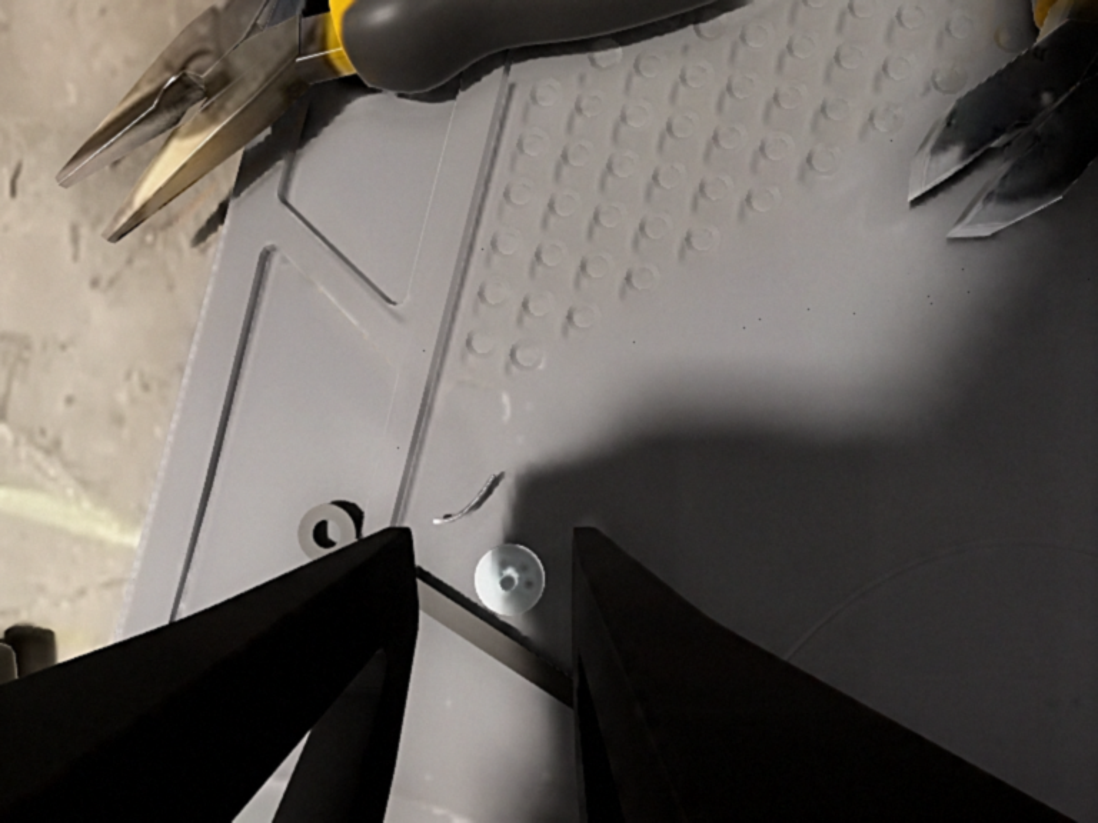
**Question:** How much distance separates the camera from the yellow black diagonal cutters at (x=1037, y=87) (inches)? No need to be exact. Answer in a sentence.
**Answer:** Along the camera's viewing axis, the yellow black diagonal cutters at (x=1037, y=87) is 3 in out.

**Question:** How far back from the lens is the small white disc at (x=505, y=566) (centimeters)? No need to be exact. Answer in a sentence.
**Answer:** From where the picture was taken, the small white disc at (x=505, y=566) is about 10 cm away.

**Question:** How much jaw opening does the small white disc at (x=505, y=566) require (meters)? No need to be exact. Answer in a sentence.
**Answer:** The real width of the small white disc at (x=505, y=566) is roughly 0.01 m.

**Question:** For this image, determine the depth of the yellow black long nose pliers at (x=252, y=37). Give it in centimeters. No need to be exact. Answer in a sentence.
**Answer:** The distance between the lens and the yellow black long nose pliers at (x=252, y=37) is 9 cm.

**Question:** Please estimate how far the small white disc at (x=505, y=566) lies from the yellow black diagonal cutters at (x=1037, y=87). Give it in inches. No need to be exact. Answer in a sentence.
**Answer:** Measured in 3D, the distance from the small white disc at (x=505, y=566) to the yellow black diagonal cutters at (x=1037, y=87) is 4 in.

